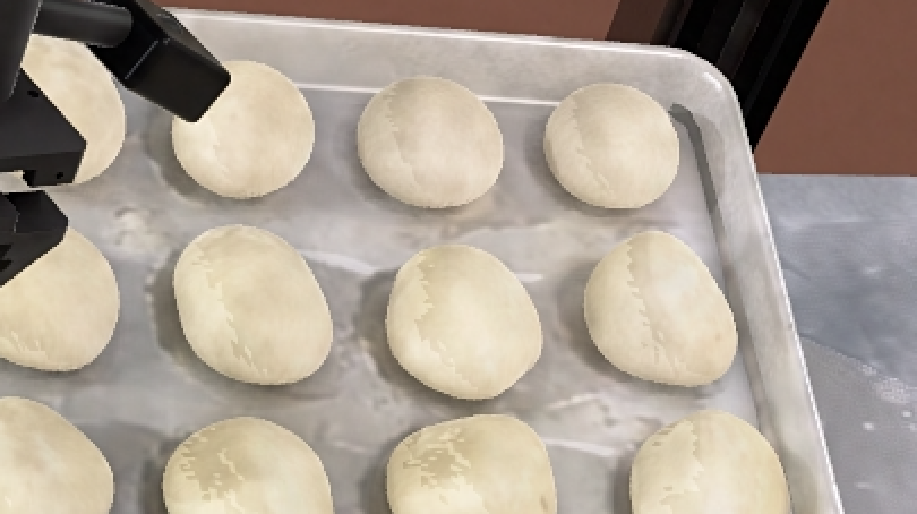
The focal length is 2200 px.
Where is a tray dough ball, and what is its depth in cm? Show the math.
Position in the image: (404, 125)
Opposite edges: (358, 142), (502, 142)
Apparent size = 502 - 358 = 144 px
True size ~ 6.3 cm
Depth = focal length * true size / apparent size = 2200 * 6.3 / 144 = 96.2 cm
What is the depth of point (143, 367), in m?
0.875
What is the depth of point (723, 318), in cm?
92.7
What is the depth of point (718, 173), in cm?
100.6
